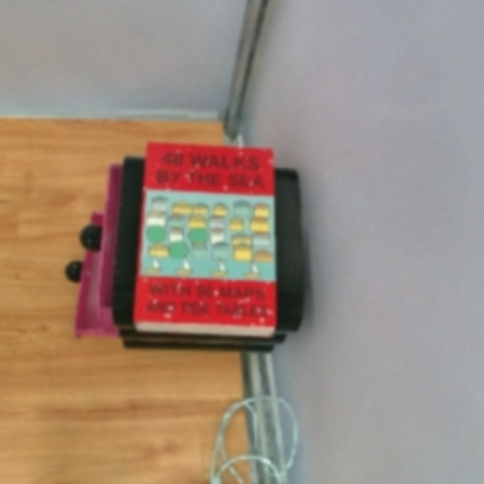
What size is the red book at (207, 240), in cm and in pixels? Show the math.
True span ≈ 19.8 cm
Edge pixels: (204, 334), (212, 146)
Apparent span = √((212 − 204)² + (334 − 146)²) = 188 px
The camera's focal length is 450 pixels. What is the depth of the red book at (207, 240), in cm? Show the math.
Distance from the camera = focal length × true span / apparent span = 450 × 19.8 / 188 = 47.4 cm
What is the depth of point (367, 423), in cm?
37.6
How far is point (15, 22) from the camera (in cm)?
57.4
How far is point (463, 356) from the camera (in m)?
0.253
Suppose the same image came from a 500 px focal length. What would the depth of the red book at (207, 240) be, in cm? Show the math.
Distance from the camera = focal length × true span / apparent span = 500 × 19.8 / 188 = 52.7 cm
